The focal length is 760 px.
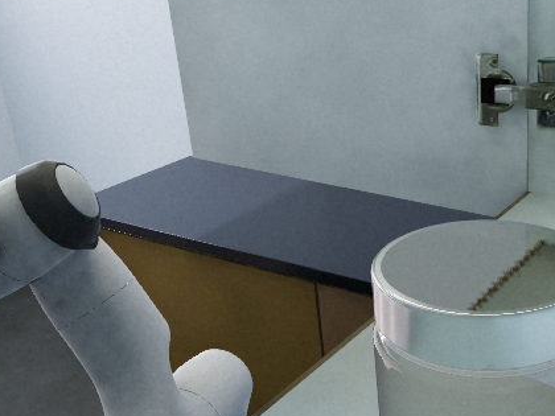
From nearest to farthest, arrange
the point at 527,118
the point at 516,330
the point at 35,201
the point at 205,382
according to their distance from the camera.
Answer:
1. the point at 516,330
2. the point at 527,118
3. the point at 35,201
4. the point at 205,382

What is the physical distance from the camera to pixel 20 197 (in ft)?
2.638

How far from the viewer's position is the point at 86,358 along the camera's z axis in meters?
0.923

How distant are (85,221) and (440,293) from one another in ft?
2.105

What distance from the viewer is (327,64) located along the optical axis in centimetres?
74.4

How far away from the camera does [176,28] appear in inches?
35.01

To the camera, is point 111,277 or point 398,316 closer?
point 398,316

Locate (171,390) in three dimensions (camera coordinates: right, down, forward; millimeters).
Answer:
(-125, 217, 913)

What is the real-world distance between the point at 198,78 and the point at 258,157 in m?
0.120

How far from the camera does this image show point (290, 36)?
767 millimetres

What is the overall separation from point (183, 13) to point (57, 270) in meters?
0.325

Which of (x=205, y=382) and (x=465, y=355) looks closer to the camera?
(x=465, y=355)

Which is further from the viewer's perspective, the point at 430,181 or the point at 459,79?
the point at 430,181

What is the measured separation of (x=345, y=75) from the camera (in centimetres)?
73.2

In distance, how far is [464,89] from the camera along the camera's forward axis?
2.108 ft

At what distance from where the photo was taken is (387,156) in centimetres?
72.8

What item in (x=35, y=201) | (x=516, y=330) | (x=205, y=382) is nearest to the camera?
(x=516, y=330)

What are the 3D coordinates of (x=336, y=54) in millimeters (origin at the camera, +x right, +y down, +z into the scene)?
(58, -149, 732)

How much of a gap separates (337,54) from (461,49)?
0.459ft

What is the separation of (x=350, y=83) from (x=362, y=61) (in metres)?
0.028

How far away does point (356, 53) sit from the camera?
714 mm

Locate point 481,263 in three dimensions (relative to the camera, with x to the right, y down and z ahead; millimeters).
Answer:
(71, 19, 255)
